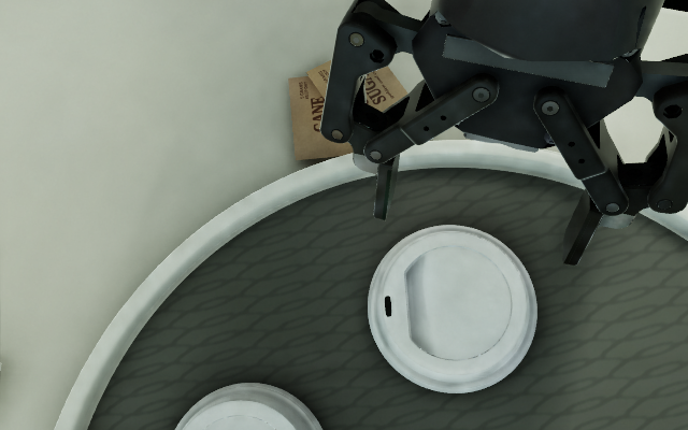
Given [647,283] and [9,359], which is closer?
[647,283]

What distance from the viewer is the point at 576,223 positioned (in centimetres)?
27.8

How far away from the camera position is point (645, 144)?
1.244ft

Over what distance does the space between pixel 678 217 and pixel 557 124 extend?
0.153m

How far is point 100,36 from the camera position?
1.447 feet

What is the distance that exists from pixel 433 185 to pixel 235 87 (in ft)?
0.511

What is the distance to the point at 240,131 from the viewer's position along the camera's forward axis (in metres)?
0.409

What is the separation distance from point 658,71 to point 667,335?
0.554 ft

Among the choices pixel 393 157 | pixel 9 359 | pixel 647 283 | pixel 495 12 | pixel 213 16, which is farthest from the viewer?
pixel 213 16

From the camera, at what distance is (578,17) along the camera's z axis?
0.180 m

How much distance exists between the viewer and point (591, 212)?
0.259m

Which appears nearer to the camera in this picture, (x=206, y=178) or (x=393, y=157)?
(x=393, y=157)

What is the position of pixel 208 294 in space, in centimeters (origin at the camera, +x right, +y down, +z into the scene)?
(-7.9, 4.6, 35.7)

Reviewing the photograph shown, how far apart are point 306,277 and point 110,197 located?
15.2cm

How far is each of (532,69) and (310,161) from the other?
7.90 inches

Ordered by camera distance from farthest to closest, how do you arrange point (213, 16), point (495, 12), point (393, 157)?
point (213, 16) > point (393, 157) > point (495, 12)

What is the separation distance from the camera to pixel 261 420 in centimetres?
31.7

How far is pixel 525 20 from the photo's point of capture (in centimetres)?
18.3

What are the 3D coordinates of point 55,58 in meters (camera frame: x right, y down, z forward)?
(-0.208, -0.113, 0.440)

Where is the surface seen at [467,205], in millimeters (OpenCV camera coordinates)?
(72, -5, 356)

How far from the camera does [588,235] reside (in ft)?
0.880

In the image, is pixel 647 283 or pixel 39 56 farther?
pixel 39 56

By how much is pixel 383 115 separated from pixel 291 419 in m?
0.164
